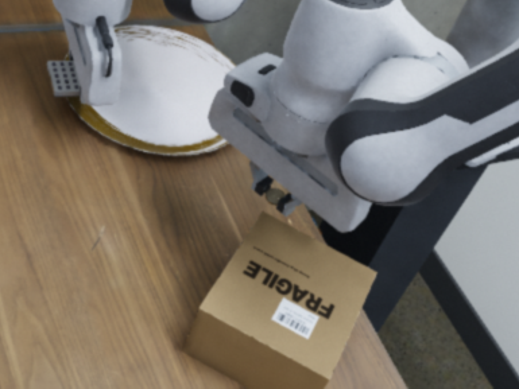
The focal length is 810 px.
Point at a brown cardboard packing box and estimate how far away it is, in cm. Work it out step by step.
Location: (286, 323)
Opposite edges: (242, 384), (319, 241)
Span in pixels = sqrt((319 - 242)^2 + (384 - 241)^2) = 162 px
Physical span ≈ 17.4 cm
Depth = focal length * physical span / span in pixels = 810 * 17.4 / 162 = 87.0 cm
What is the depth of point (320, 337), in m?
0.820
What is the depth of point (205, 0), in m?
0.847
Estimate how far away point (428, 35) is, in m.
0.726
